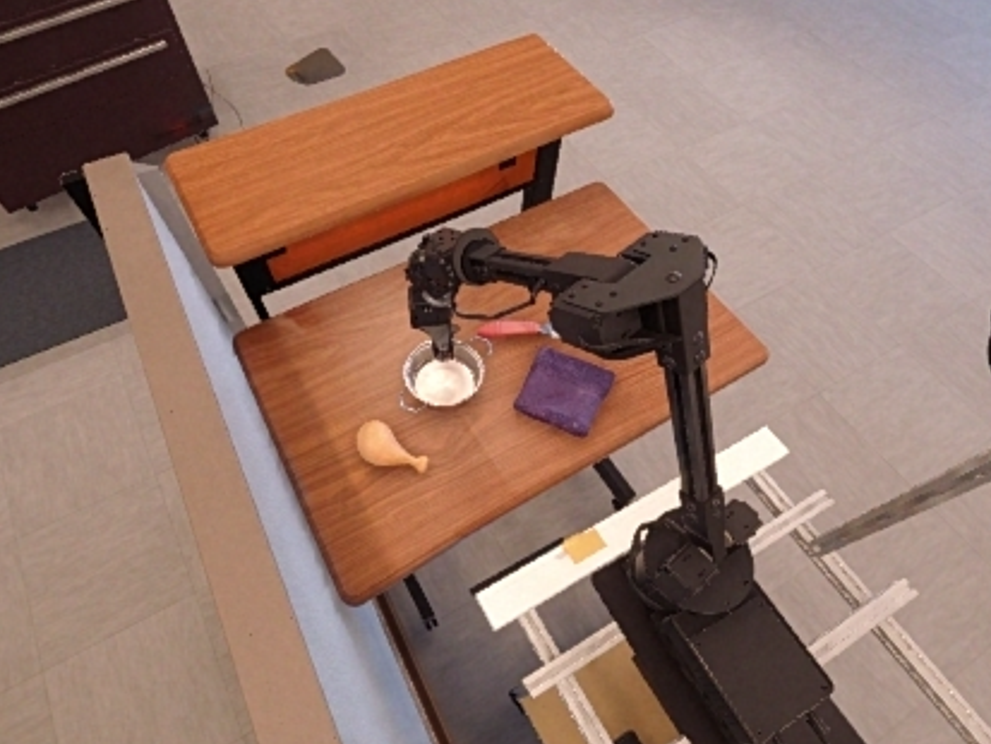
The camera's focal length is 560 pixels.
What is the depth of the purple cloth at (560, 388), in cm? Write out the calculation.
Physical size ≈ 9.8 cm
Opposite edges: (528, 374), (599, 407)
Size in pixels = √((599 - 528)² + (407 - 374)²) = 78 px
Depth = focal length · physical size / size in pixels = 560 · 9.8 / 78 = 70.4 cm
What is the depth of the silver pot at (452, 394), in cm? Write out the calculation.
Physical size ≈ 10.0 cm
Opposite edges: (403, 374), (481, 374)
Size in pixels = 481 - 403 = 78 px
Depth = focal length · physical size / size in pixels = 560 · 10.0 / 78 = 71.8 cm
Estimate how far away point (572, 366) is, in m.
0.72
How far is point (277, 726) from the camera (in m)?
0.35
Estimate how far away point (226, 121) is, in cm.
193.0
